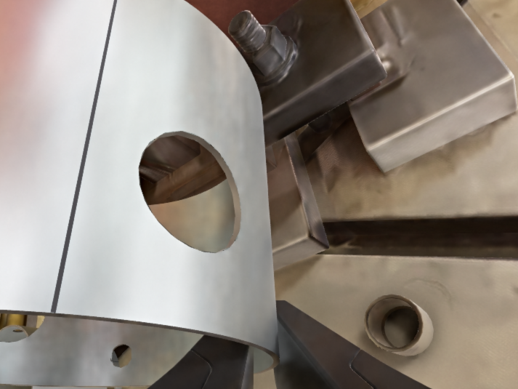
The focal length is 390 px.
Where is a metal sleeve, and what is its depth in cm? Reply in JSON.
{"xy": [380, 315], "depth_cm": 19.6}
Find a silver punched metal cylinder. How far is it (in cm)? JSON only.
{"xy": [14, 182], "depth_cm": 5.3}
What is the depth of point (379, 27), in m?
0.232
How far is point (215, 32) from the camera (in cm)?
9.1
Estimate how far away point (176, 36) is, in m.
0.080
